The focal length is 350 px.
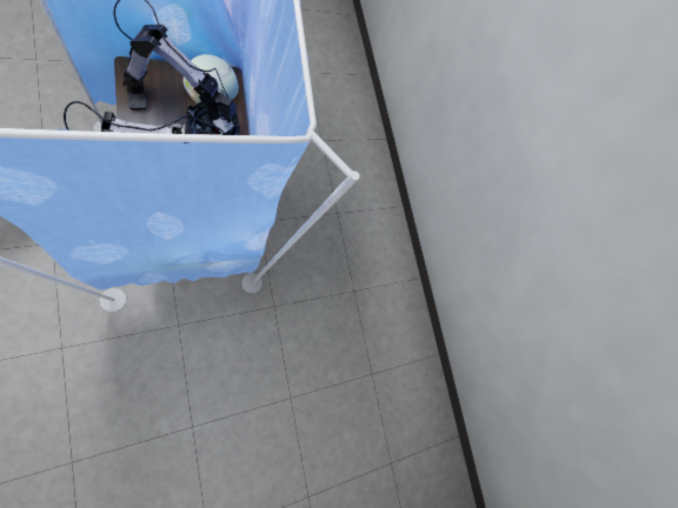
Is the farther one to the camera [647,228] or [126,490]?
[126,490]

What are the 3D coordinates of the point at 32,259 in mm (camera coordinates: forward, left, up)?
(1915, 1735, -29)

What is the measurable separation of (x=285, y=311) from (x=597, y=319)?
1.705 m

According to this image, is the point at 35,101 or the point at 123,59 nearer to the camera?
the point at 123,59

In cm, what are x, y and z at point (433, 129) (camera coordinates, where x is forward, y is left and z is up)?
(243.6, -64.9, 85.8)

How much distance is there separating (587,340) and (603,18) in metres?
1.375

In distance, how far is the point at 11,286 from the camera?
185.6 centimetres

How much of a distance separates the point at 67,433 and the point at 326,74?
117.53 inches

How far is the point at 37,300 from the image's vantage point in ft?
6.183

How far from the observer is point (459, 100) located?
2.186 meters

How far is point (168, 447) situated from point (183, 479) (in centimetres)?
19.5

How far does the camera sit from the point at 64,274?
1954mm

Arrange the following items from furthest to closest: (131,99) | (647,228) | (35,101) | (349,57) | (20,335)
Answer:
(349,57) > (35,101) > (20,335) > (131,99) > (647,228)

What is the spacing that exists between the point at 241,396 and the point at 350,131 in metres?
2.133

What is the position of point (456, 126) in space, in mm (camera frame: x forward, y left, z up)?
(2243, -738, 811)

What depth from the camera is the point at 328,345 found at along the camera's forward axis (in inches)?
95.42

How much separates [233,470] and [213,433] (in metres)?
0.252

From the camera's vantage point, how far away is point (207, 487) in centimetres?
199.6

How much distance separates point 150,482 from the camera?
6.241 ft

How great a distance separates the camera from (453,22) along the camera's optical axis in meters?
2.142

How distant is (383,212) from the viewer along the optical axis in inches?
110.39

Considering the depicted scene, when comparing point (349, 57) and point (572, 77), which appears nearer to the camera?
point (572, 77)

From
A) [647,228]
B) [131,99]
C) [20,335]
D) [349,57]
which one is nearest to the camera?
[647,228]
